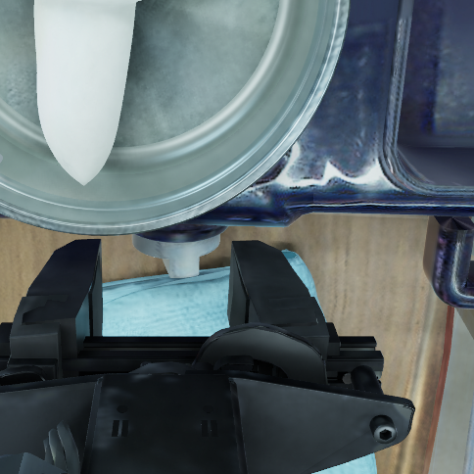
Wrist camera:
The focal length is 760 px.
- is it lined up with the spot at pixel column 182, row 302 within 1 cm or not
- No.
- For alignment with the spot at pixel column 213, row 281, what lateral step should the arm take? Tell me briefly.
- 1.5 cm to the right, more or less.
- how much further forward from the fingertips to the spot at pixel column 182, row 302
Tell me briefly.
- 3.5 cm from the fingertips.
